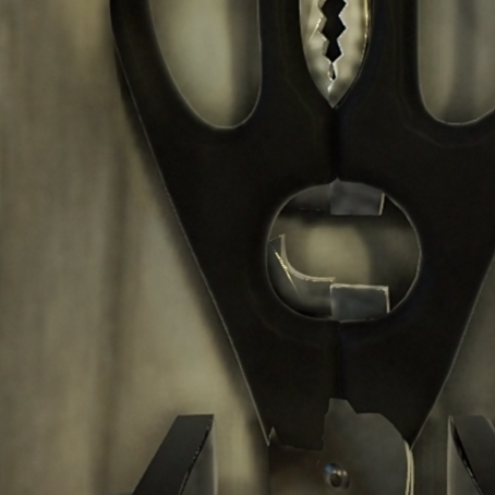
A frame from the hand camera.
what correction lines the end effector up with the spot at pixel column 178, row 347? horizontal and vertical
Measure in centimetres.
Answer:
left by 2.8 and up by 1.7
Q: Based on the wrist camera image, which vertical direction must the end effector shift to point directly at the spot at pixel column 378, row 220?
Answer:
up
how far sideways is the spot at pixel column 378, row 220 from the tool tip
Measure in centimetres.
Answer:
right by 0.9
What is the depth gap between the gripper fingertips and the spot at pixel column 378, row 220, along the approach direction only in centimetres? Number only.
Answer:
1.5
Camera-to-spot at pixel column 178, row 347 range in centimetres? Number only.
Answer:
15.3
